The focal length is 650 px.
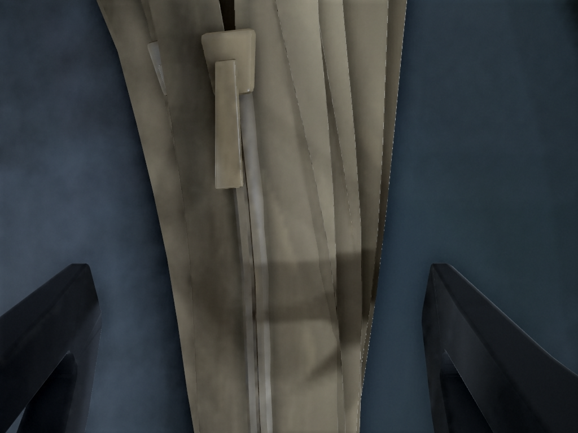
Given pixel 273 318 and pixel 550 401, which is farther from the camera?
pixel 273 318

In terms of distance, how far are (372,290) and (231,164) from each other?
0.121ft

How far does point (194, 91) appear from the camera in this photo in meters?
0.10

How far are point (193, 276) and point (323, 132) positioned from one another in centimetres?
3.3

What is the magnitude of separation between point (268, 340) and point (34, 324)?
0.124 feet

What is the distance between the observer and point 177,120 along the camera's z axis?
10.4 cm

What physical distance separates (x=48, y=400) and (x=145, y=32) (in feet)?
0.20

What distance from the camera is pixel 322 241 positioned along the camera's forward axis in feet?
0.35

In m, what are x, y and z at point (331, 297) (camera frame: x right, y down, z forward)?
(0.007, 0.014, 0.109)

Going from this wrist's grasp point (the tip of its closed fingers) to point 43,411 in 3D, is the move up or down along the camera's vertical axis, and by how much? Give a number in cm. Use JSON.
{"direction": "down", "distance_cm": 1.7}

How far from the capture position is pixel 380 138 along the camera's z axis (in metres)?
0.11

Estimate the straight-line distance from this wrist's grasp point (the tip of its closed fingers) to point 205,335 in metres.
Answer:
0.01

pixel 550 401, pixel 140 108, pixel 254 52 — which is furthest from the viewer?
pixel 140 108

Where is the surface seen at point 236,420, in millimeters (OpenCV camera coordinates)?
(-9, 36, 115)

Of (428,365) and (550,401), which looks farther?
(428,365)

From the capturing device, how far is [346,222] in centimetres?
11.1

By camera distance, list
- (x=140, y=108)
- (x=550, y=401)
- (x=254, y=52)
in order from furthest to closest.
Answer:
(x=140, y=108) > (x=254, y=52) > (x=550, y=401)

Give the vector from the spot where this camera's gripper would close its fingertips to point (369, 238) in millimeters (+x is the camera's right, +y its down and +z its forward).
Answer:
(19, -9, 0)

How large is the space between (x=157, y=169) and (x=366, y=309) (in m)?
0.05

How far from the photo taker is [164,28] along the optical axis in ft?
0.33

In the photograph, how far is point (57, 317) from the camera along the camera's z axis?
94mm

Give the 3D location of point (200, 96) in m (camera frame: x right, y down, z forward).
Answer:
(-0.014, -0.018, 0.100)

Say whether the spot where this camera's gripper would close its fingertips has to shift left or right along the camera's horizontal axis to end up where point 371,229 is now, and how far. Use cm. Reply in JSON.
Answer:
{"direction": "right", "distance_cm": 1.9}

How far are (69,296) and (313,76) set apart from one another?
5.1 centimetres

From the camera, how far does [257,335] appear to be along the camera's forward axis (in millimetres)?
108

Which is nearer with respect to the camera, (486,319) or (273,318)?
(486,319)

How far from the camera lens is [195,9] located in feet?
0.32
